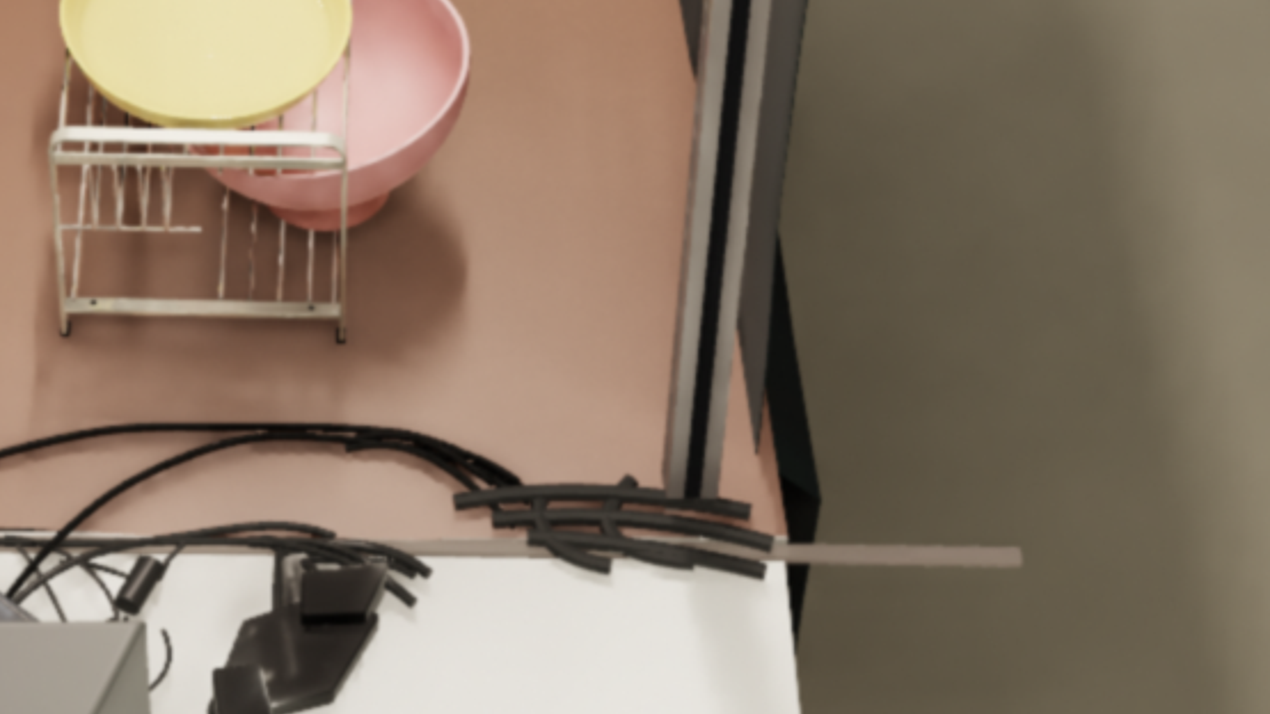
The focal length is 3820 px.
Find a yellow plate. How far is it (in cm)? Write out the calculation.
Location: (188, 53)
Opposite edges: (60, 19), (352, 19)
Size in the image = 352 − 60 = 292 px
Physical size ≈ 18.4 cm
Distance = focal length × physical size ÷ size in the image = 3820 × 18.4 ÷ 292 = 240.7 cm
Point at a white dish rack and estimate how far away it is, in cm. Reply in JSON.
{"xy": [218, 307], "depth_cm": 244.5}
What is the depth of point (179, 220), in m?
2.535
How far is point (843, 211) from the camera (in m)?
3.479
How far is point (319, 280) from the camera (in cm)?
249.8
